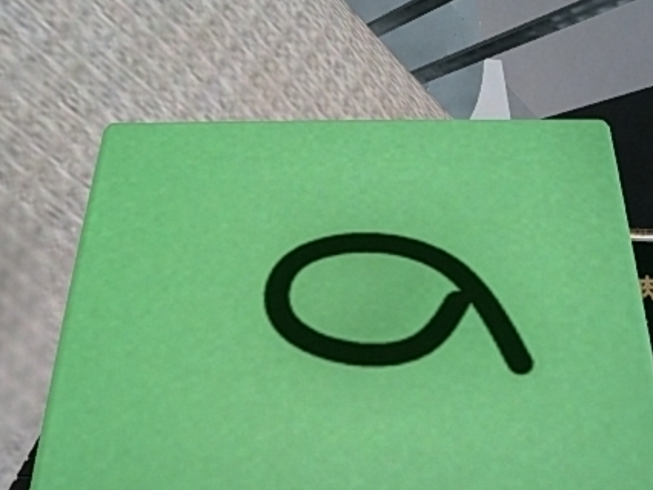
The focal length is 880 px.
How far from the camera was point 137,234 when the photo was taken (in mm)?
112

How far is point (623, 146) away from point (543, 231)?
58.3cm

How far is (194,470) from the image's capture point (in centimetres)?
9.5

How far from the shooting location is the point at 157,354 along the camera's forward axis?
4.05 inches

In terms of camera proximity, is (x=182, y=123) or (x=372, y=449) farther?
(x=182, y=123)

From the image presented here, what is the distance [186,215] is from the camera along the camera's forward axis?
0.114 meters

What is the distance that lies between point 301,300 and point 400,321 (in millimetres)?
12

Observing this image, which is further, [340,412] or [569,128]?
[569,128]

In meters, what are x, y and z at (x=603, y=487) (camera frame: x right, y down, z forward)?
(0.029, 0.026, 0.092)

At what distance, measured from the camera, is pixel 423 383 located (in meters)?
0.099

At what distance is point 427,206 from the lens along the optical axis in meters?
0.114

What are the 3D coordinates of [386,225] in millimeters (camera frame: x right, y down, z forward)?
(8, -3, 112)

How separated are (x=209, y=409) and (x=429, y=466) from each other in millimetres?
25

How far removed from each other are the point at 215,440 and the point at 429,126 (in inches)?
2.07

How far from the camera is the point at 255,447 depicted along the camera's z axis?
9.6 centimetres

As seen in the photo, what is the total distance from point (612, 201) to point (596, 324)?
0.061ft

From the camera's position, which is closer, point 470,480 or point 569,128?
point 470,480

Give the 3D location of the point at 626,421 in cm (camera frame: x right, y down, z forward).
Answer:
(3.3, 2.0, 9.6)

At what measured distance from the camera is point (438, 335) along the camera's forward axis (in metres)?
0.103

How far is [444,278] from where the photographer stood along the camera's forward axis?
107 mm

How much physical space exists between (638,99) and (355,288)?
63.0 cm
